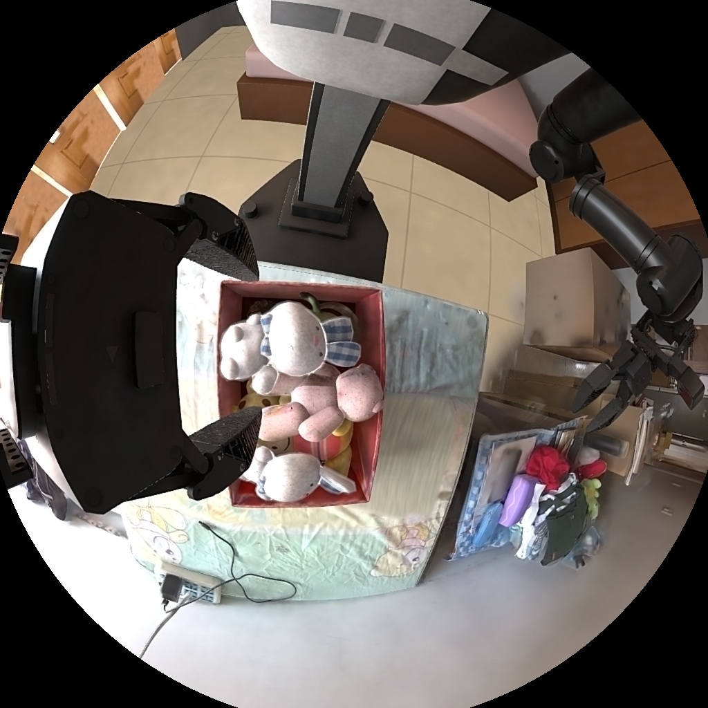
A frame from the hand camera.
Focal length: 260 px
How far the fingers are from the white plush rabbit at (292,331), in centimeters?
2.9 cm
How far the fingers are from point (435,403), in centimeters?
37.4 cm
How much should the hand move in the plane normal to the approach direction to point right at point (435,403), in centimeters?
20.2 cm to the right, 11.8 cm down
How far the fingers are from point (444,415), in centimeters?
40.1 cm
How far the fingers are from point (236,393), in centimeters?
19.2 cm
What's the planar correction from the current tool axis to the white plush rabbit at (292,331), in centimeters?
1.8 cm to the right, 1.0 cm up
